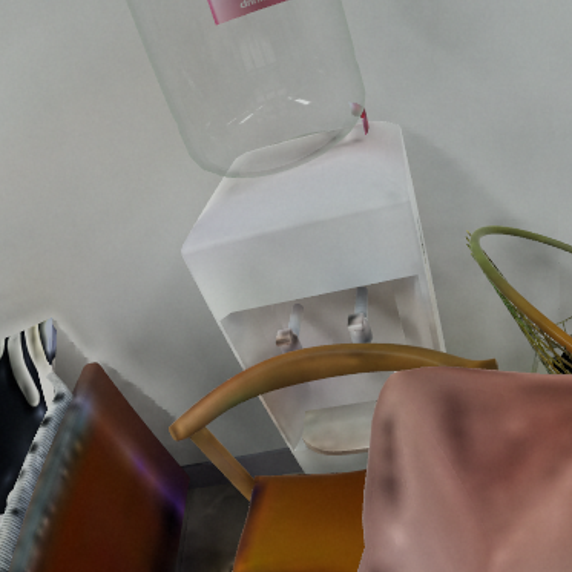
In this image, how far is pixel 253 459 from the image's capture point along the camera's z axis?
129.4 centimetres

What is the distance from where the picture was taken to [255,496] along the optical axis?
67.5cm

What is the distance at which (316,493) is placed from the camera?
0.62m

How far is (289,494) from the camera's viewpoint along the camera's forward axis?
0.63 m

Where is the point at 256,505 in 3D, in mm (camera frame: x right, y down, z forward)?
(-49, 297, 653)

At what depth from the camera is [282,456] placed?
50.33 inches

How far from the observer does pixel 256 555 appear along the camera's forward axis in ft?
1.90

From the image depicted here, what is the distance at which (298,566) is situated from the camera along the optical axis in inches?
21.58

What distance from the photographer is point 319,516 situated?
23.08 inches

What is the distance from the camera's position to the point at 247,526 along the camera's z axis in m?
0.63
